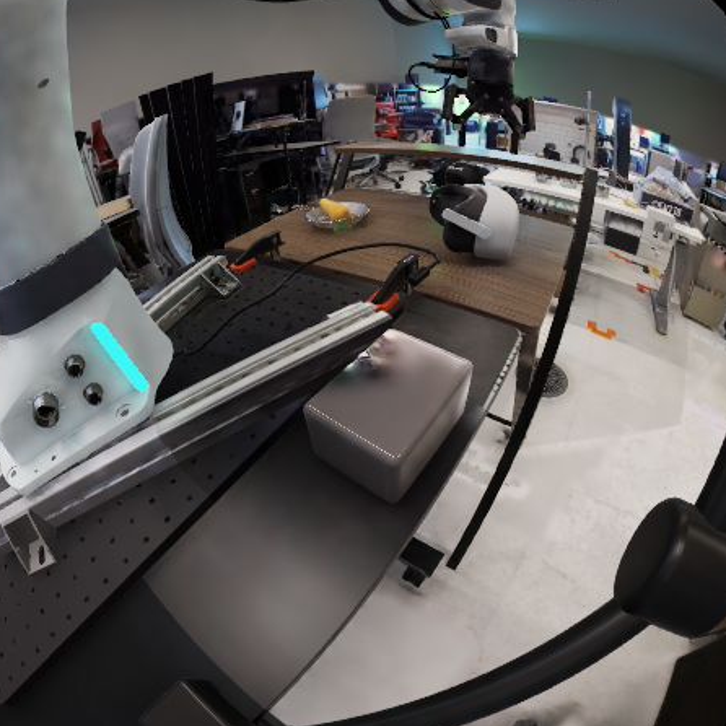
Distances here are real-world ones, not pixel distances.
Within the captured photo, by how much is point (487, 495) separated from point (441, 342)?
1.768 ft

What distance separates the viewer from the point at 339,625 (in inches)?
7.22

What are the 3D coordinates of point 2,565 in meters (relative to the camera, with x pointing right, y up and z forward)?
(-0.341, -0.193, 0.173)

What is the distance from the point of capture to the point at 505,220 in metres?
0.472

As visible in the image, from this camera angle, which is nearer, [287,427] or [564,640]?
[564,640]

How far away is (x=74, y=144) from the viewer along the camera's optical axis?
17.0 cm

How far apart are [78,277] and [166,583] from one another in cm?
23.5

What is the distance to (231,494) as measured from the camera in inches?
10.31

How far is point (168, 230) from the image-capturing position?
106.2 cm

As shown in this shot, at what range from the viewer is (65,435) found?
0.728 feet

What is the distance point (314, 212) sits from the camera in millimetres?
735

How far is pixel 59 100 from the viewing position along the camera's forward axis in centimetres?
13.1

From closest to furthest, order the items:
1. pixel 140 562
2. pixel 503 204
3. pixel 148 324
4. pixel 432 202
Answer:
pixel 140 562
pixel 148 324
pixel 503 204
pixel 432 202

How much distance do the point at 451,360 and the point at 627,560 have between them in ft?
0.671

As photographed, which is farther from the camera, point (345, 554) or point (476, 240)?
point (476, 240)

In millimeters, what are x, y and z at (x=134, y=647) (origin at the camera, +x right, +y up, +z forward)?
(-160, -203, 160)

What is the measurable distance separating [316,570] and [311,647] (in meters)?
0.055
